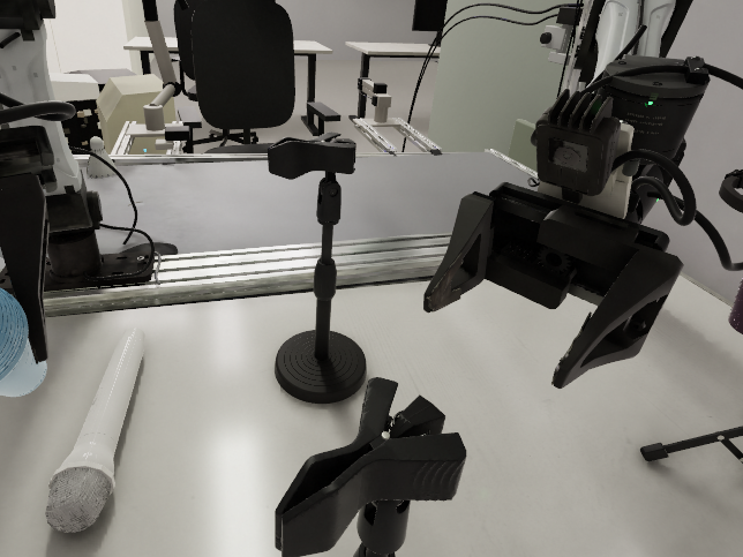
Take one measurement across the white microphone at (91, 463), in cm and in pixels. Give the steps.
True size: about 17.3 cm
Edge pixels: (59, 530), (139, 366)
Size in the image = sqrt((139 - 59)^2 + (530 - 366)^2) = 182 px
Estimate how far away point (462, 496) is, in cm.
42.3
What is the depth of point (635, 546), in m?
0.391
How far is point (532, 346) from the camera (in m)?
0.610
